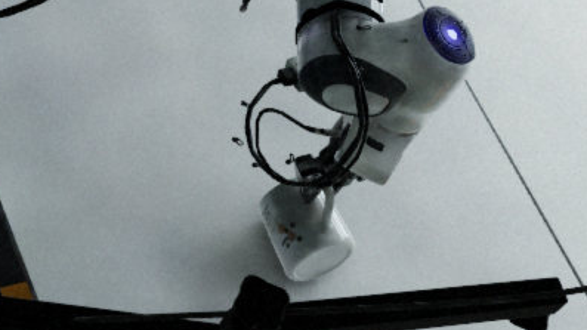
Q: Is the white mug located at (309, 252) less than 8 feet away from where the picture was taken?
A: yes
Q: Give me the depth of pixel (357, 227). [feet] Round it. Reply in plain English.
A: Estimated at 6 feet.
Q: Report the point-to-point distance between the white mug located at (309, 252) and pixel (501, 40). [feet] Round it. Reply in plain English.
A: Approximately 2 feet.
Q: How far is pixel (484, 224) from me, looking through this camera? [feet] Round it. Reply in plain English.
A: It's 6 feet away.
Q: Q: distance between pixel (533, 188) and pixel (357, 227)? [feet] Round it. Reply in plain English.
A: Around 1 foot.
